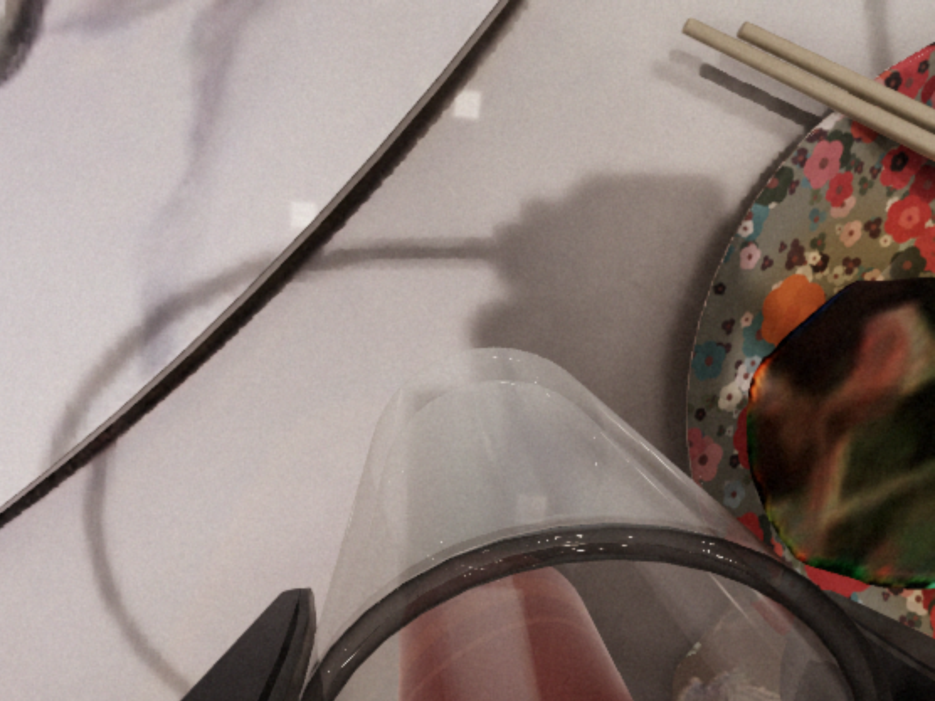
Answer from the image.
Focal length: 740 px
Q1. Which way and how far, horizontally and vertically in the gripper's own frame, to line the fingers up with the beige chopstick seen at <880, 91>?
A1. 11.2 centimetres to the right and 4.7 centimetres up

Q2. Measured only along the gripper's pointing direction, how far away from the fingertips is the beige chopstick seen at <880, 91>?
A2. Roughly 15.4 centimetres

